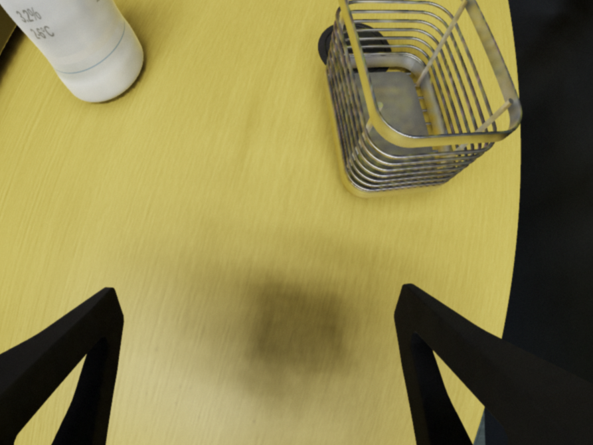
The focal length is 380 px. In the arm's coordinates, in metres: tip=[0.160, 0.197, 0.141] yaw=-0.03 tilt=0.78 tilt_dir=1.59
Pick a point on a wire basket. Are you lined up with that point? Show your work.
Wire basket: pixel (374, 131)
Where the gripper would land if it went straight down: (268, 302)
Gap right in the image: about 0.074 m
Gap up in the image: about 0.109 m
Image right, in the arm's axes = (cos(yaw), sin(yaw)) = (cos(-0.03), sin(-0.03)) = (1.000, -0.030)
Image up, in the arm's axes = (-sin(yaw), cos(yaw)) = (0.030, 1.000)
Move = gap right * image right + gap up * image up = 0.074 * (1.000, -0.030) + 0.109 * (0.030, 1.000) = (0.077, 0.107) m
New position = tip + move = (0.160, 0.197) + (0.077, 0.107) = (0.237, 0.304) m
Distance to move = sqrt(0.077^2 + 0.107^2) = 0.132 m
Lined up (within 0.02 m)? 0.132 >= 0.02, so no
